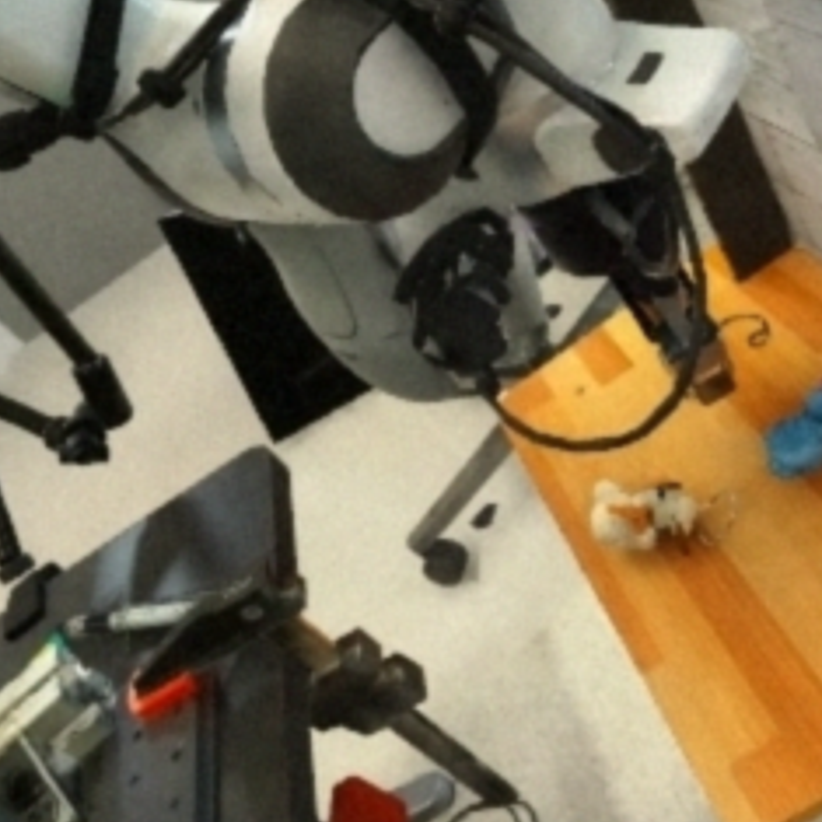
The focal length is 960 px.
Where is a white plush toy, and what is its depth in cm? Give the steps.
Location: (652, 512)
Edge pixels: (594, 510), (699, 521)
Size in pixels = sqrt((699 - 594)**2 + (521 - 510)**2) = 106 px
Actual size ~ 6.1 cm
Distance from the camera = focal length * actual size / size in pixels = 960 * 6.1 / 106 = 55.2 cm
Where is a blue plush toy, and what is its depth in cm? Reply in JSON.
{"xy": [795, 456], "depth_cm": 53.9}
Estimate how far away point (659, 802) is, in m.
1.090
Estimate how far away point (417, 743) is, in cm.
53.0
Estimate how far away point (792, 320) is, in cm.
64.1
